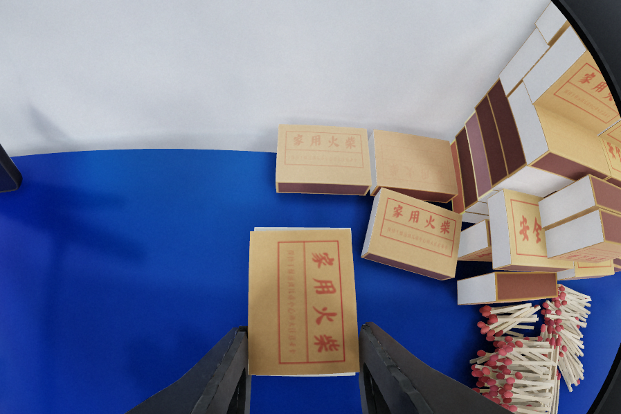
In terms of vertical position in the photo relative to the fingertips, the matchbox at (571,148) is further up.
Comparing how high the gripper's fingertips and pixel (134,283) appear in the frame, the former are lower.
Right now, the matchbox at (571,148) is 12.9 centimeters from the gripper tips.
